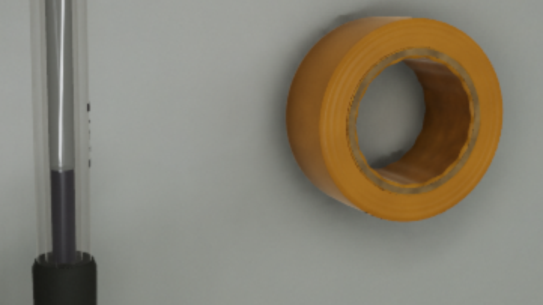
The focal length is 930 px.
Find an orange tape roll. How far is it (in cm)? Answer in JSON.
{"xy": [318, 80], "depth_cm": 18.6}
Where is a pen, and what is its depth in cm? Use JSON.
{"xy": [54, 160], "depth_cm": 13.9}
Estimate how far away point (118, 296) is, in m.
0.20
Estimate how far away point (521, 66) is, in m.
0.21
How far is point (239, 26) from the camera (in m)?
0.19
